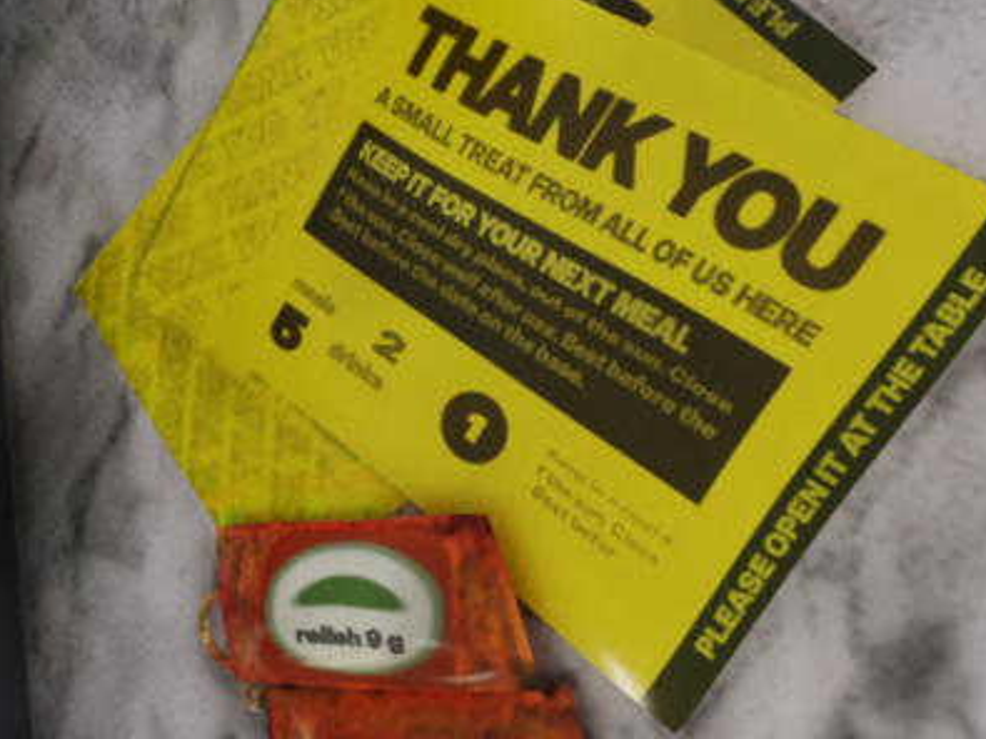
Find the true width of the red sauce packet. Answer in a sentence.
I'd estimate 0.031 meters.
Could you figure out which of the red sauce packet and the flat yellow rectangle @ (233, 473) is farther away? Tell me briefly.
The flat yellow rectangle.
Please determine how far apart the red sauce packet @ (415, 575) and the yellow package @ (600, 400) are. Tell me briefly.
0.046 meters or so.
